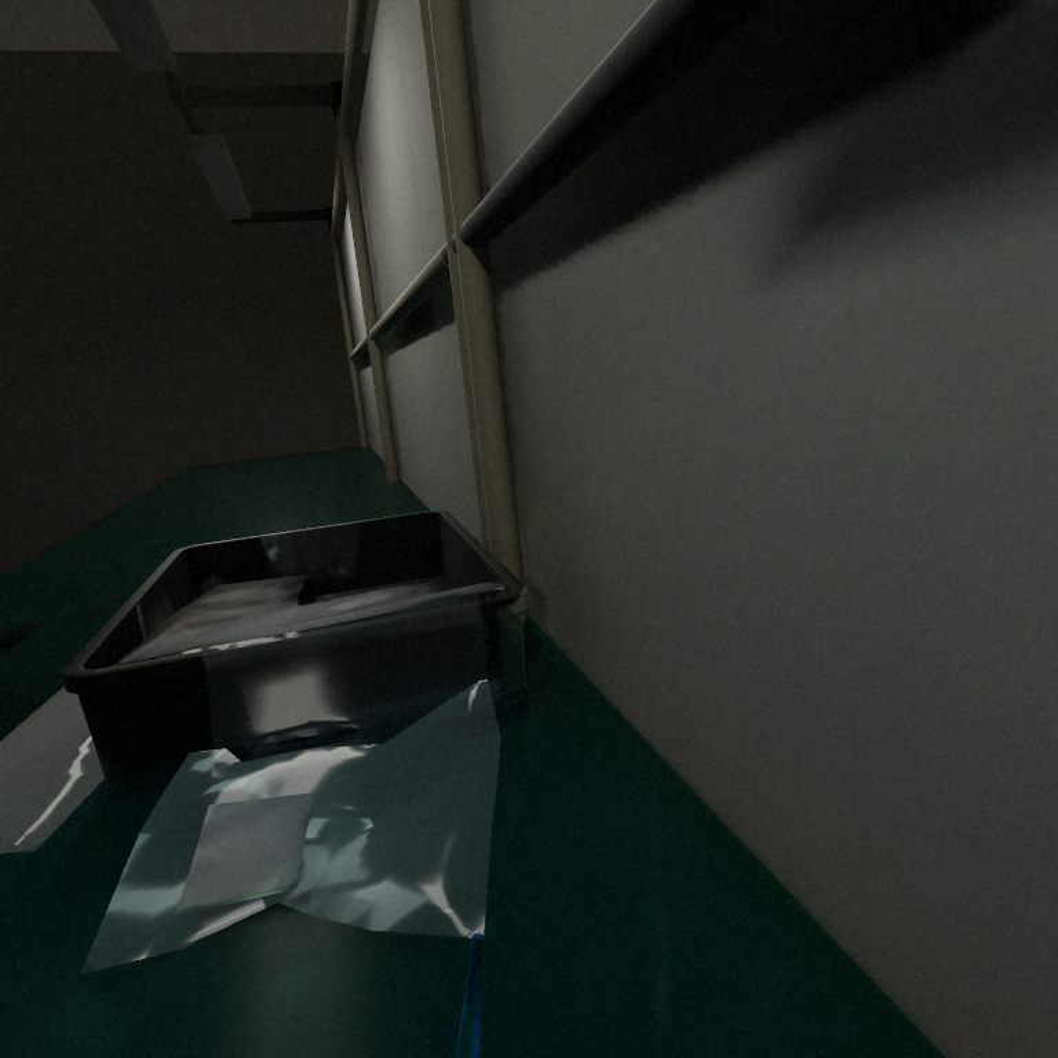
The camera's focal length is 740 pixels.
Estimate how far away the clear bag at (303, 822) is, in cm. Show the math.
Physical size ≈ 18.8 cm
Edge pixels: (136, 838), (494, 805)
Apparent size = √((494 - 136)² + (838 - 805)²) = 360 px
Distance = focal length × physical size / apparent size = 740 × 18.8 / 360 = 38.6 cm
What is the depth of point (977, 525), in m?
0.20
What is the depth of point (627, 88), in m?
0.30
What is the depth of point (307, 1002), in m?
0.29
